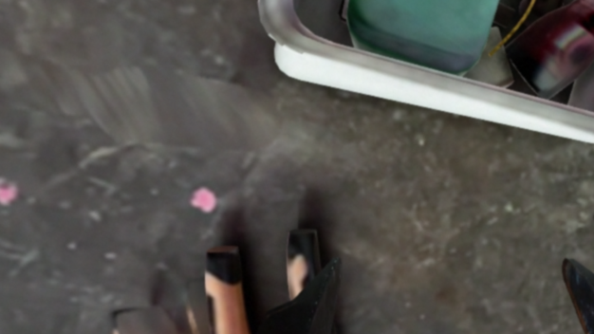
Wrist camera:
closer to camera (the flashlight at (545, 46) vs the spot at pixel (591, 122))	The spot at pixel (591, 122)
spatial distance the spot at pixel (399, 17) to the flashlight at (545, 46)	71 mm
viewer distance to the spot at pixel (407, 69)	136 mm
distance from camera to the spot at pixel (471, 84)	129 mm
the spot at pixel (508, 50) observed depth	181 mm
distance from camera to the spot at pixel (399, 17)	164 mm
